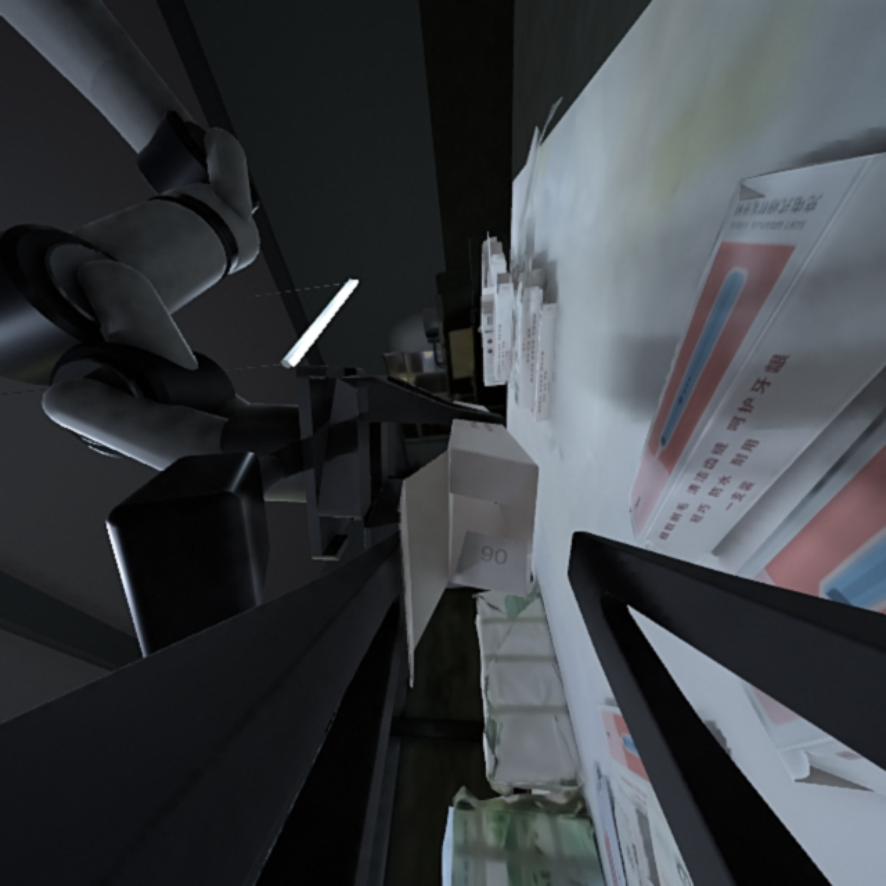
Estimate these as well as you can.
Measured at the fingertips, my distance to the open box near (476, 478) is 24 mm.
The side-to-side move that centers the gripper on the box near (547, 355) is 155 mm to the right.
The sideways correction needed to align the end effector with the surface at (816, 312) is 101 mm to the right.
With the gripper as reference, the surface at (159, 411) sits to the left.
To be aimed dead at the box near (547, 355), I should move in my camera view up.
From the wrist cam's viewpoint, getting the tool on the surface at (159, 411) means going up.
